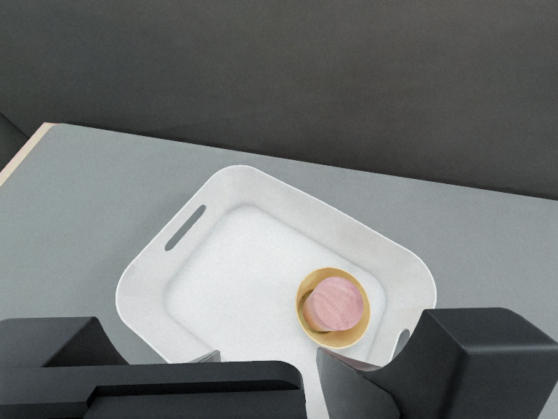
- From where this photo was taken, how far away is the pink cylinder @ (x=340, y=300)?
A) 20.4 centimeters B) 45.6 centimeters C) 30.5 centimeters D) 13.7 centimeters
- A) 20.4 centimeters
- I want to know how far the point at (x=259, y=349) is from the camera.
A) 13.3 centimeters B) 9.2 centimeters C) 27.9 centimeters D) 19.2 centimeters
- C) 27.9 centimeters
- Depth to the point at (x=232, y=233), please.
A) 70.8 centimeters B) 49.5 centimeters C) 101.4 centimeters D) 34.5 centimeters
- D) 34.5 centimeters
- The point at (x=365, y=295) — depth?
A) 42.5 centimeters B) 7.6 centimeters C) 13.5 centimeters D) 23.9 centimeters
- D) 23.9 centimeters
